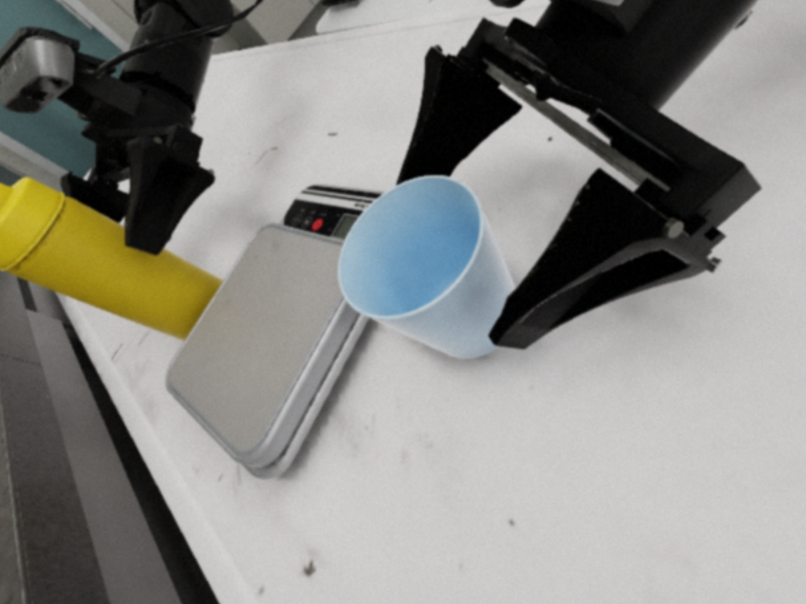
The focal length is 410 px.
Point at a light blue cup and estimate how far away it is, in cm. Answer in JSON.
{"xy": [456, 287], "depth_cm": 16.0}
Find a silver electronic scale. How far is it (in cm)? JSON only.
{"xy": [292, 292], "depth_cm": 28.0}
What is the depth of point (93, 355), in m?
0.460
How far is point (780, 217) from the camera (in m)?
0.188
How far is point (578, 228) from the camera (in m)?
0.125
